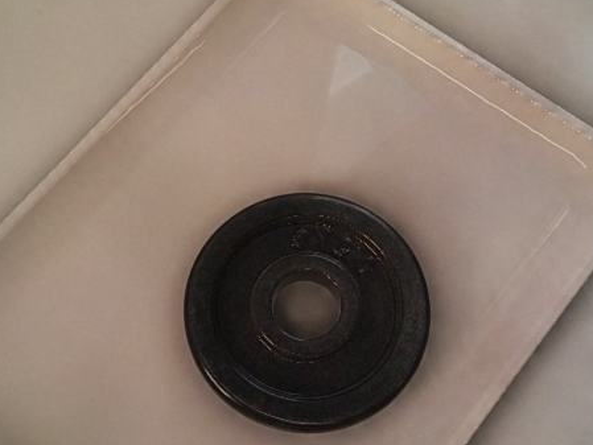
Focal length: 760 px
Point [173, 410] lies at roughly 286 mm from the camera.
Relative to the camera, the black plate seen at [307, 231] sits at a depth of 301 mm.
Relative to the camera, point [289, 266] sits at a depth of 292 mm.
The black plate seen at [307, 231] and point [287, 371] are 56 mm apart.
In this image, the depth of point [287, 371] is roughly 281 mm.
Relative to the camera, point [5, 189] sits at a depth of 322 mm.
